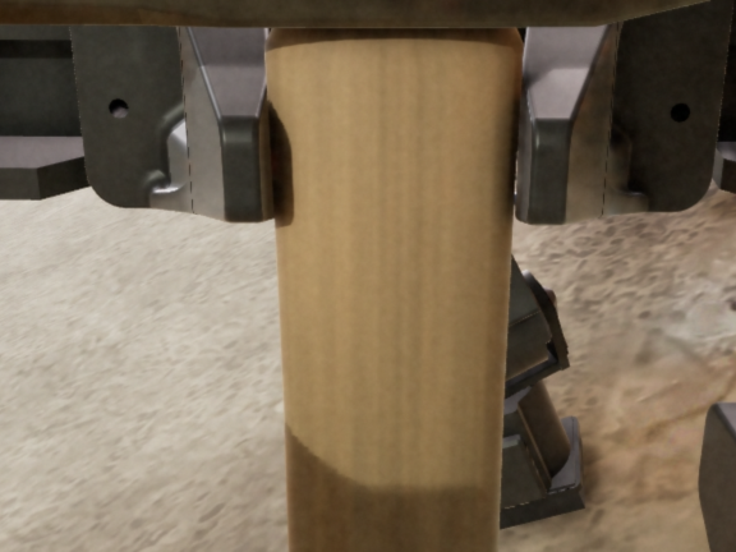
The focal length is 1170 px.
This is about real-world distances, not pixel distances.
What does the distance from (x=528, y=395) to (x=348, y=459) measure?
49.2 cm

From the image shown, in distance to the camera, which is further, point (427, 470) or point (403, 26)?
point (427, 470)

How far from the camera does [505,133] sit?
0.403 feet

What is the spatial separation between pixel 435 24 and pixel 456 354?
0.125 feet

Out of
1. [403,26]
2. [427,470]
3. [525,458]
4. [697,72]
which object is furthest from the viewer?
[525,458]

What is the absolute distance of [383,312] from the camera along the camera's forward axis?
0.128 m

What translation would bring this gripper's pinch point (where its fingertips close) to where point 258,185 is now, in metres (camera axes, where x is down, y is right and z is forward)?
(-0.026, -0.008, 0.008)

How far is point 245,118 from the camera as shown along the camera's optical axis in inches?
4.68

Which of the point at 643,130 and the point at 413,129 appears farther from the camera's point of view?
the point at 643,130

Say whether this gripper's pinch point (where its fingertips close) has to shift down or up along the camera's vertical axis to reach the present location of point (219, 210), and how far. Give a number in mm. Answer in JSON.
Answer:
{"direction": "up", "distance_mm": 24}

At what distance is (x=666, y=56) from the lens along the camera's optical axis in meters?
0.178

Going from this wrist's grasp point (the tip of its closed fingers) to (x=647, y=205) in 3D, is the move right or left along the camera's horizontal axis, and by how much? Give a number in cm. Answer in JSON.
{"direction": "right", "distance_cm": 4.7}

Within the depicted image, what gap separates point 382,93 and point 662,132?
7.9 centimetres

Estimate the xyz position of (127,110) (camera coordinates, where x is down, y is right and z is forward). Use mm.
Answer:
(-26, -38, 188)

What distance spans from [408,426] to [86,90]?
0.083 meters

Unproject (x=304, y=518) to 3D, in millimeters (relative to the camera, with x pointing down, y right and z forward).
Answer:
(29, -8, 143)

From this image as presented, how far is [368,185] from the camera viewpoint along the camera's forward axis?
12.2cm

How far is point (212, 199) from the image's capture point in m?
0.131

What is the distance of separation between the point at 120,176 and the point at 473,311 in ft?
0.265

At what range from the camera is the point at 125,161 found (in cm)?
18.8

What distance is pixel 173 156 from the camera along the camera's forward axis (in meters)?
0.178

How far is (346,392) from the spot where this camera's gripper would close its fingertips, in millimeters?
20

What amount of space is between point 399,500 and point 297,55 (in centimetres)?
5.3

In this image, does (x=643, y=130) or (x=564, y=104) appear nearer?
(x=564, y=104)

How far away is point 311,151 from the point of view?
4.80 inches

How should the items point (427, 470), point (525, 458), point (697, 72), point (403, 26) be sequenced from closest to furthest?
point (403, 26) < point (427, 470) < point (697, 72) < point (525, 458)

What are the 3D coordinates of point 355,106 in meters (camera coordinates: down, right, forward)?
(-0.017, -0.001, 0.119)
